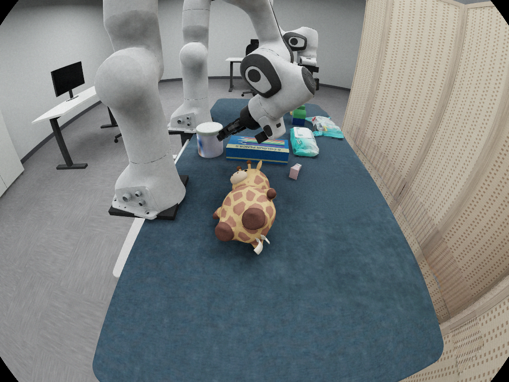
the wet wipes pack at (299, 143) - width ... 0.09 m.
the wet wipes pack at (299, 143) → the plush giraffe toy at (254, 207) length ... 0.45 m.
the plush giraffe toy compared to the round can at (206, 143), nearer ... The plush giraffe toy.
